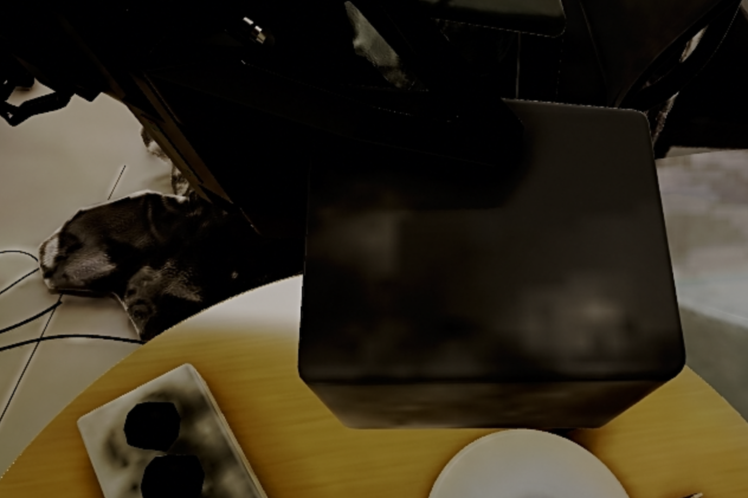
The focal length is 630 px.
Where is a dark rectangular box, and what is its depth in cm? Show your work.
Location: (593, 297)
Opposite edges: (303, 263), (672, 263)
Span in the image = 672 - 303 = 369 px
Actual span ≈ 8.2 cm
Distance from the camera = focal length * actual span / span in the image = 630 * 8.2 / 369 = 14.0 cm
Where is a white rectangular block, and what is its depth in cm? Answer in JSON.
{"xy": [143, 451], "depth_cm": 41.3}
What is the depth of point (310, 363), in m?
0.132
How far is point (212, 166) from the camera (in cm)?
17.5
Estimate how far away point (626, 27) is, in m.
1.001
